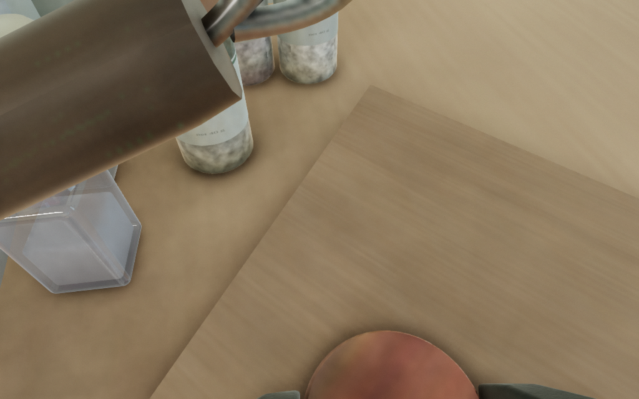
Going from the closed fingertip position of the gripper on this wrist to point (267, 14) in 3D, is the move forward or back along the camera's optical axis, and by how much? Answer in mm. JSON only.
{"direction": "back", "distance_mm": 49}

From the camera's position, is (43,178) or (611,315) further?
(611,315)

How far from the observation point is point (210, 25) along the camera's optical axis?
0.272 ft

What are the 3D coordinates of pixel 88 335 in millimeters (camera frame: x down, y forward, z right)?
(67, 199, -113)

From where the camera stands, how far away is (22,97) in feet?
0.240

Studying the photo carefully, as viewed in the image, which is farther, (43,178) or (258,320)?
(258,320)

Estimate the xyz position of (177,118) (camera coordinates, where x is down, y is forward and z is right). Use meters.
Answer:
(-0.016, 0.082, -0.029)

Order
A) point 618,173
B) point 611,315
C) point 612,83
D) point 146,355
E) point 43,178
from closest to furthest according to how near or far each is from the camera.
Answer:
point 43,178 < point 611,315 < point 146,355 < point 618,173 < point 612,83

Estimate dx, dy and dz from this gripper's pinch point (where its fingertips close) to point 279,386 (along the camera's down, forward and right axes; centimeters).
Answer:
(0.5, 2.0, -4.0)

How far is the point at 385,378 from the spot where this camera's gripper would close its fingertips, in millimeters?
7

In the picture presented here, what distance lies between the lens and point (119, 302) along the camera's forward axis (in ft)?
0.690

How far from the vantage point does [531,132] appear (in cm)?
28.9

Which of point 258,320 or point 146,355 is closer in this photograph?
point 258,320

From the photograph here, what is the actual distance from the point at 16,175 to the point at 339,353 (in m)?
0.111

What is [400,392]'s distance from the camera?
0.137m

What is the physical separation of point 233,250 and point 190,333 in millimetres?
50

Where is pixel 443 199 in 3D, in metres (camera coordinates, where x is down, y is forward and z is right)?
(0.000, 0.212, 0.065)

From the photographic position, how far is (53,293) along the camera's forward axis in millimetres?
214

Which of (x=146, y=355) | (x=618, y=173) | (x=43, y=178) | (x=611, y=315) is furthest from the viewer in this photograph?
(x=618, y=173)

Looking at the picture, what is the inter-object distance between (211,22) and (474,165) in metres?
0.182

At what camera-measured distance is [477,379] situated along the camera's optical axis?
156 millimetres

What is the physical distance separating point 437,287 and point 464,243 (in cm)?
2.9

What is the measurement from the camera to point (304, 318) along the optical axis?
17.2 centimetres

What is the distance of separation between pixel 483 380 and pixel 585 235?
94 mm

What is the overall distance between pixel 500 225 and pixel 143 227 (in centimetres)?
19.7

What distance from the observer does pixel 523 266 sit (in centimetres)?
18.7

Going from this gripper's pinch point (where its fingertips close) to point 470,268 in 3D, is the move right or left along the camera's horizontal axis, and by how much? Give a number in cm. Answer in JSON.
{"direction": "right", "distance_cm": 4.4}
